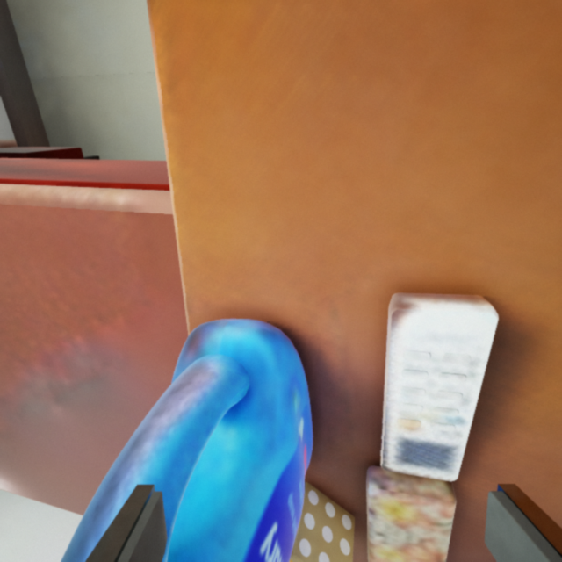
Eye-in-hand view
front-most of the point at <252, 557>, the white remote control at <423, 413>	the point at <252, 557>
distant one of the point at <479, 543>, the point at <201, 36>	the point at <479, 543>
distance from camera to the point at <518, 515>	7.0 cm
